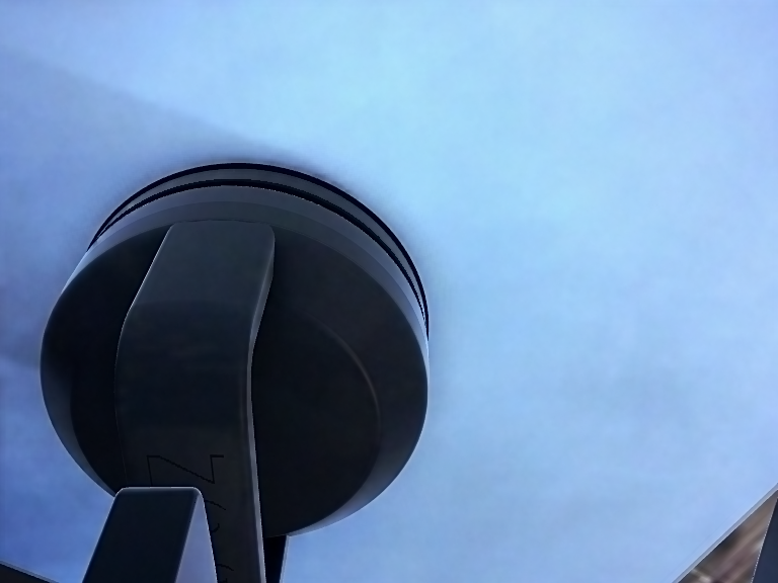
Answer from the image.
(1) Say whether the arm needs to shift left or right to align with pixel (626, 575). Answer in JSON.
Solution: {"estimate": "right"}
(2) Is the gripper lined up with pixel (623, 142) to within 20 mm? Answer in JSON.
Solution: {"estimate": false}
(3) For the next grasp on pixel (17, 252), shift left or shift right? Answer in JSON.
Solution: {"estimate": "left"}
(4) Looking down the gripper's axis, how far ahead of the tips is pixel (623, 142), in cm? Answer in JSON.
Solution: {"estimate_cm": 10.7}
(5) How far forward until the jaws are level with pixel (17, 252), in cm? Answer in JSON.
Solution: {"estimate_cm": 10.8}
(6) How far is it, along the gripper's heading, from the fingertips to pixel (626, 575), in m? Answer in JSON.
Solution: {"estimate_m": 0.107}
